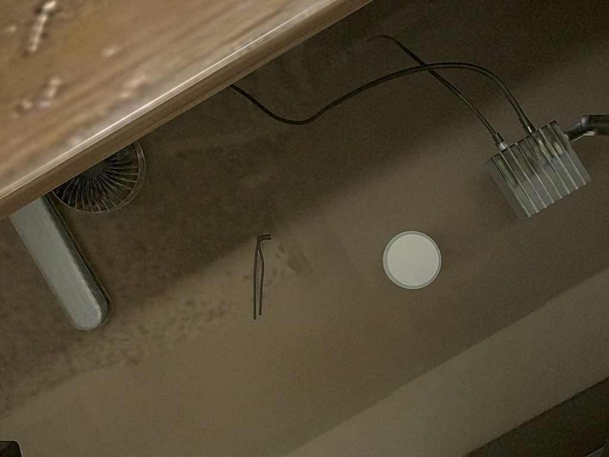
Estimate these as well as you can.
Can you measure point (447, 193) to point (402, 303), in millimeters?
approximately 197 millimeters
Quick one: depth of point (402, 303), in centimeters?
approximately 111.5 centimeters
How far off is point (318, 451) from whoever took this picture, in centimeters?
approximately 111.1 centimeters
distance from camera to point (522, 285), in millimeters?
approximately 1104 millimeters
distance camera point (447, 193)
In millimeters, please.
approximately 1120 millimeters
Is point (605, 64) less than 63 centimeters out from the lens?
no
